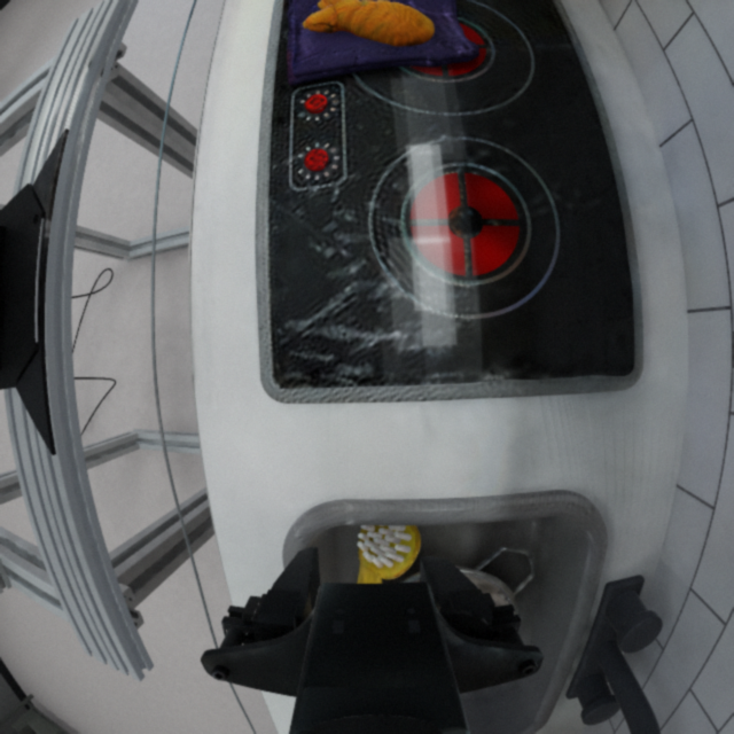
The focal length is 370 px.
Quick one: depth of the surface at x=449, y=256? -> 0.160 meters
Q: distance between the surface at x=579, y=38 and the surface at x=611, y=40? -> 0.027 meters
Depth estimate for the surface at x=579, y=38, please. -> 0.140 meters
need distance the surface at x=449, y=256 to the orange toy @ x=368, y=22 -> 0.137 meters
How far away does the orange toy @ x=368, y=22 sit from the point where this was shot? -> 0.135 meters
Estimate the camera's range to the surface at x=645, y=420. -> 0.155 meters
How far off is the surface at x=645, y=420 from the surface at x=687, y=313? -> 0.064 meters
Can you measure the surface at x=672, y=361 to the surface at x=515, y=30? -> 0.209 meters
